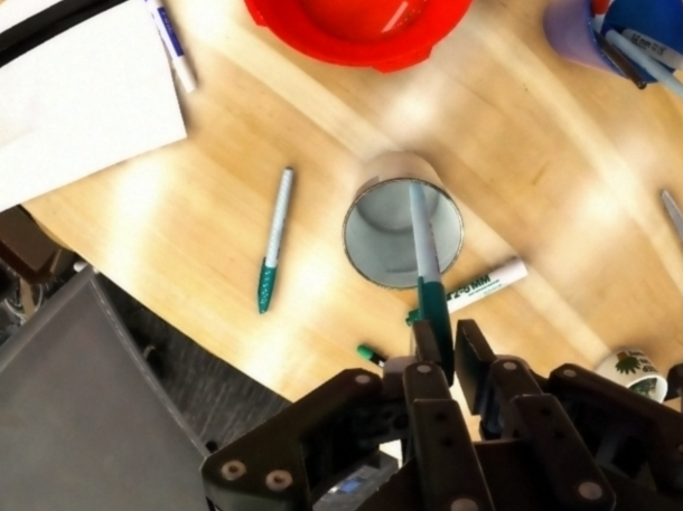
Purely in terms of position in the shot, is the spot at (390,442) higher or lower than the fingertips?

Lower.

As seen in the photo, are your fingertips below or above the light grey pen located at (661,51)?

Below.

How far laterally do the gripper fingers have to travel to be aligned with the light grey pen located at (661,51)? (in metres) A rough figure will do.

Right by 0.14 metres.

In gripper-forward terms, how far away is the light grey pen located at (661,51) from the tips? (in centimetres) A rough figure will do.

Around 6 centimetres.

